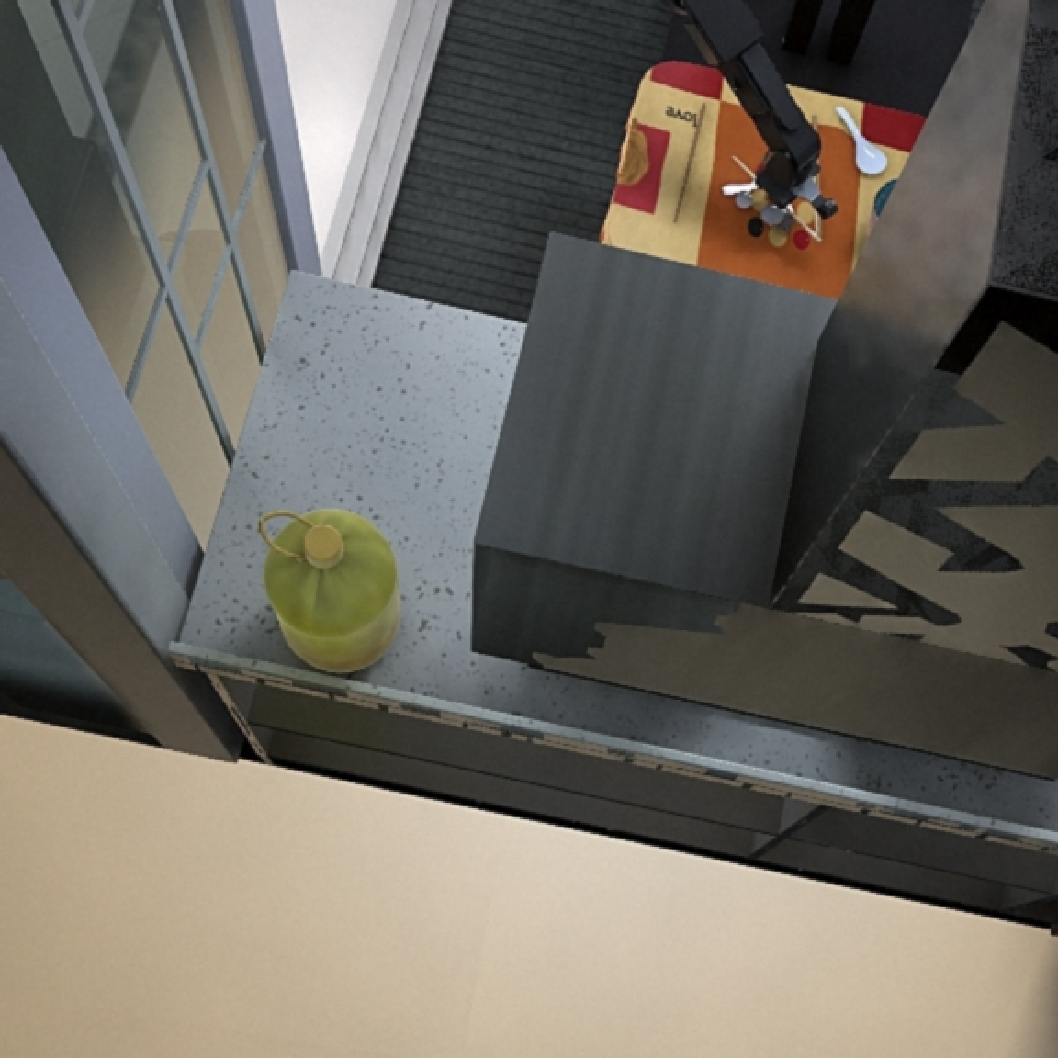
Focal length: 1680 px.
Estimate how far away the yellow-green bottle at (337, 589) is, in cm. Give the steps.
Real size ≈ 16.4 cm
Edges: (266, 594), (398, 585)
Apparent size = √((398 - 266)² + (594 - 585)²) = 132 px
Depth = focal length × real size / apparent size = 1680 × 16.4 / 132 = 208.7 cm
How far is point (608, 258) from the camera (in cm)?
165.3
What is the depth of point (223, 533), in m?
2.39
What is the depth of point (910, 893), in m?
3.18
